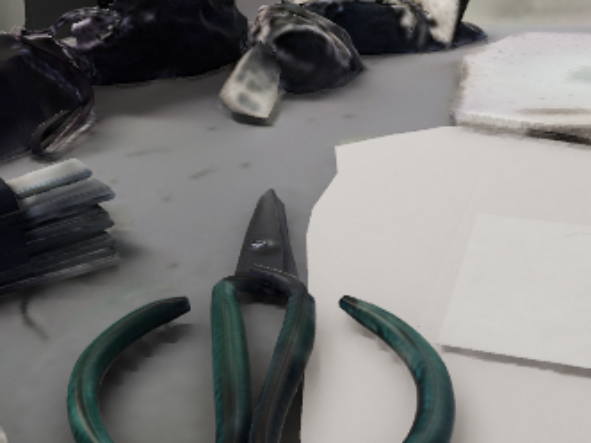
**am i right that the green handled scissors seen at x=431, y=440 is further from camera than pixel x=533, y=184**
no

**Is pixel x=533, y=59 more than 40 inches from where the picture was taken?**
no

**distance camera pixel x=267, y=43**
18.7 inches

**Tell me which of pixel x=80, y=185 and pixel x=161, y=177 sits nearer to the lens.**
pixel x=80, y=185

**Where along the depth axis is pixel x=202, y=363, counting from the camera?**
8.1 inches

**Pixel x=435, y=230 — depth?**
11.0 inches

